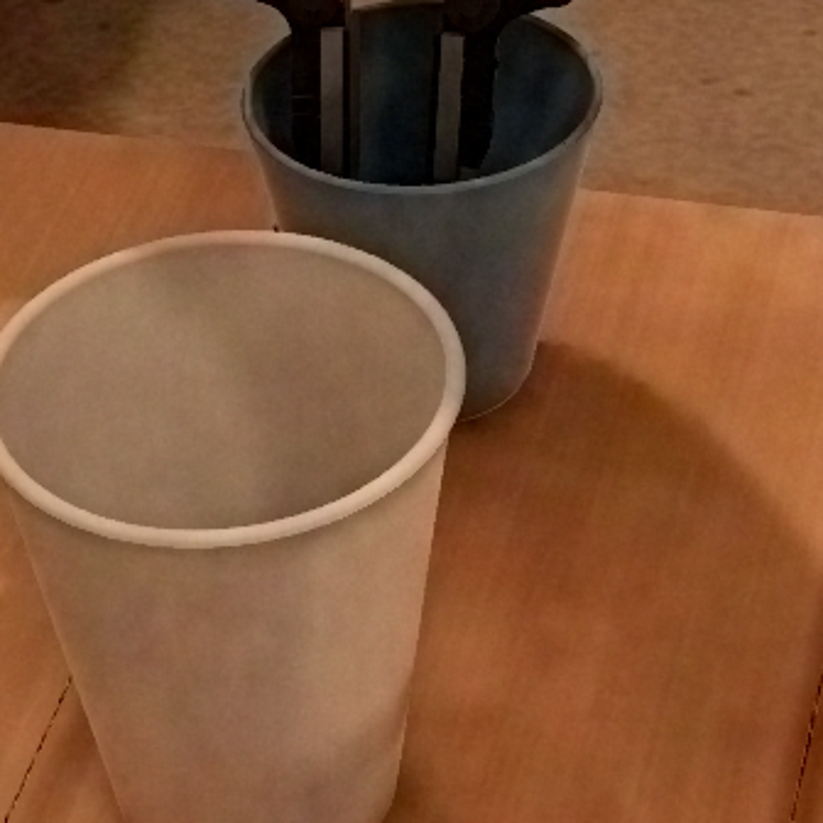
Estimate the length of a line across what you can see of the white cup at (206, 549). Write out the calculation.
Physical size: about 8.0 cm
Edge pixels: (14, 516), (425, 587)
Apparent size = sqrt((425 - 14)^2 + (587 - 516)^2) = 417 px
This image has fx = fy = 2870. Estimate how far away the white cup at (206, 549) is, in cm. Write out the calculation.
Distance from the camera = focal length * physical size / apparent size = 2870 * 8.0 / 417 = 55.1 cm
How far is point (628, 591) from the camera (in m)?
0.648
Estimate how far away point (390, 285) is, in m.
0.554
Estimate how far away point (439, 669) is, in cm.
63.3
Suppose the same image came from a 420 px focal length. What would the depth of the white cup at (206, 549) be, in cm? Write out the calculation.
Distance from the camera = focal length * physical size / apparent size = 420 * 8.0 / 417 = 8.1 cm
